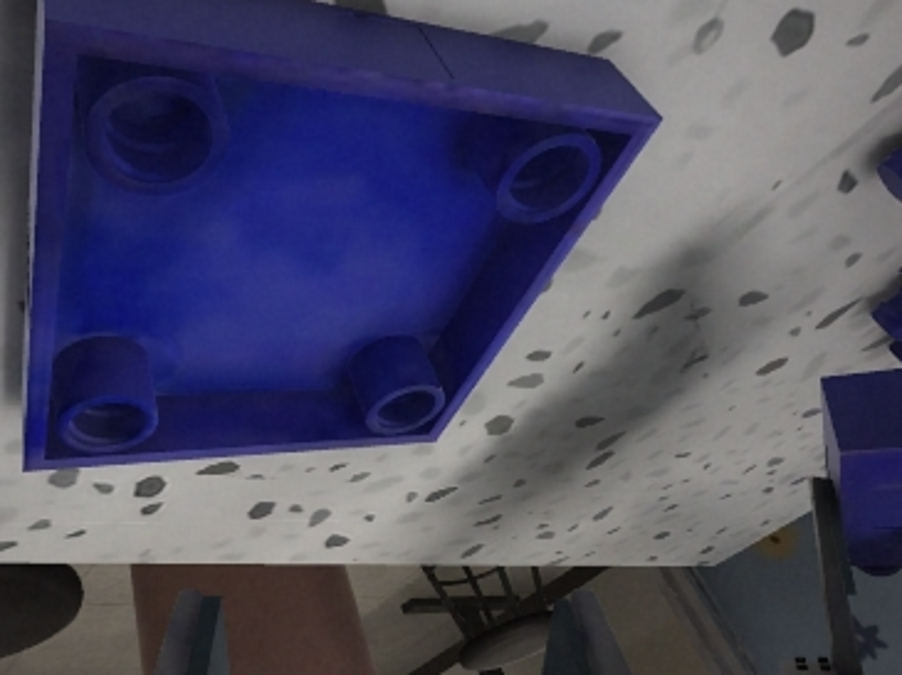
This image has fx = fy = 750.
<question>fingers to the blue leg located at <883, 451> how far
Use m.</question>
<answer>roughly 0.206 metres</answer>
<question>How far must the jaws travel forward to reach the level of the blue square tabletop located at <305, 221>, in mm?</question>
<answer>It's 140 millimetres.</answer>
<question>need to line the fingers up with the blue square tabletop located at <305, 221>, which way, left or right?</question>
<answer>The answer is left.</answer>
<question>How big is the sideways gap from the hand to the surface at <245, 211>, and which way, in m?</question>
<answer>About 0.037 metres to the left.</answer>
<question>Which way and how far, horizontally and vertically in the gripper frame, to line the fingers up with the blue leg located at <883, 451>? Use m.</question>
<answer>You'd move 0.168 metres to the right and 0.046 metres down.</answer>
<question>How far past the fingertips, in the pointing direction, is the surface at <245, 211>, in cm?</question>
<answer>Approx. 13.2 centimetres.</answer>
